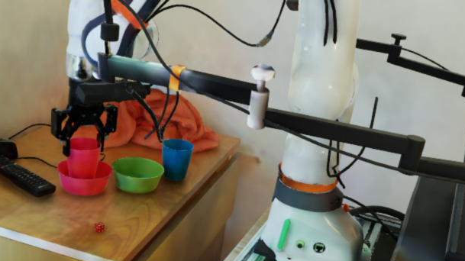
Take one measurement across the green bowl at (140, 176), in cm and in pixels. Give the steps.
Real size ≈ 10.6 cm
Opposite edges: (113, 175), (161, 175)
Size in pixels = 161 − 113 = 48 px
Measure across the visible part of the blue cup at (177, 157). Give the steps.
Real size ≈ 10.6 cm
Opposite edges: (177, 138), (177, 180)
Size in pixels = 180 − 138 = 42 px
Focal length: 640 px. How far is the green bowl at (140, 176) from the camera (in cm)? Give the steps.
Distance from the camera = focal length × real size ÷ size in pixels = 640 × 10.6 ÷ 48 = 141.3 cm
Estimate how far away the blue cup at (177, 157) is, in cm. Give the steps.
Distance from the camera = focal length × real size ÷ size in pixels = 640 × 10.6 ÷ 42 = 161.5 cm
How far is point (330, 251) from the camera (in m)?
1.230
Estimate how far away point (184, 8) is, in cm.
186.1
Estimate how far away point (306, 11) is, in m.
1.094
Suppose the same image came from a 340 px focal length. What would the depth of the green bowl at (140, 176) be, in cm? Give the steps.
Distance from the camera = focal length × real size ÷ size in pixels = 340 × 10.6 ÷ 48 = 75.1 cm
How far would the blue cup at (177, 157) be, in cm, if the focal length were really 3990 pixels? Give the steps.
Distance from the camera = focal length × real size ÷ size in pixels = 3990 × 10.6 ÷ 42 = 1007.0 cm
